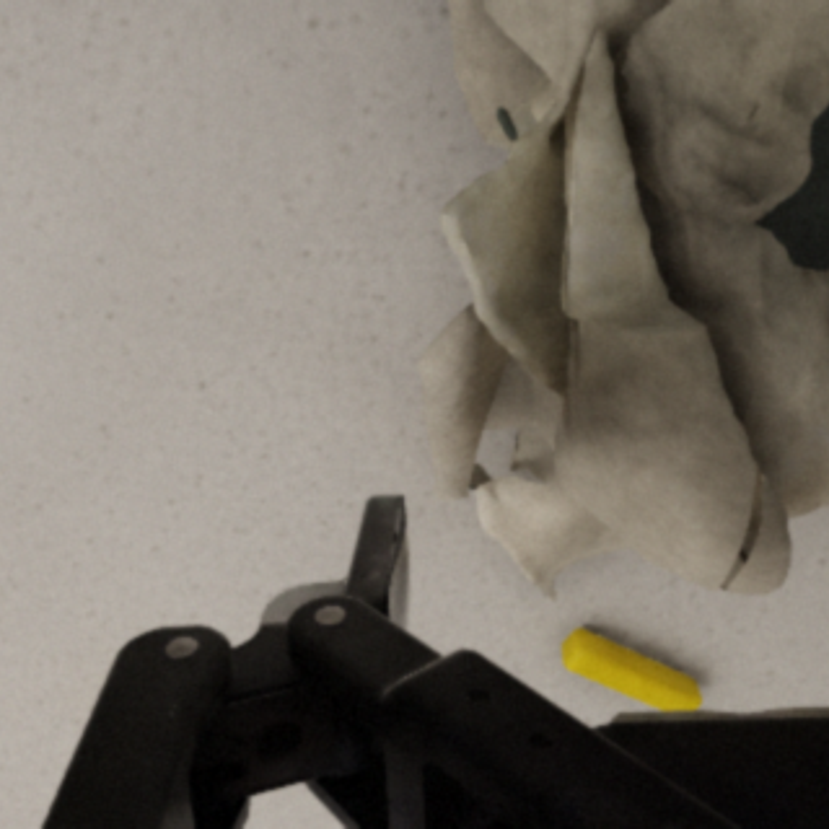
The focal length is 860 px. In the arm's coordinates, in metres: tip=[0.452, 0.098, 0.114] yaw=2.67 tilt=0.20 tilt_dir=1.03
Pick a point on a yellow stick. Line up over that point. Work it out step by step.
Yellow stick: at (599, 656)
Where the gripper would land: (599, 410)
Gap right in the image: about 0.009 m
Gap up in the image: about -0.113 m
Image right, in the arm's axes = (cos(yaw), sin(yaw)) = (cos(2.67), sin(2.67)) = (-0.891, 0.454)
Image up, in the arm's axes = (-sin(yaw), cos(yaw)) = (-0.454, -0.891)
Move = gap right * image right + gap up * image up = 0.009 * (-0.891, 0.454) + (-0.113) * (-0.454, -0.891) = (0.043, 0.105) m
Goal = tip + move = (0.452, 0.098) + (0.043, 0.105) = (0.495, 0.203) m
Distance to move = sqrt(0.043^2 + 0.105^2) = 0.113 m
Lined up before moving (within 0.02 m)? 0.113 >= 0.02, so no
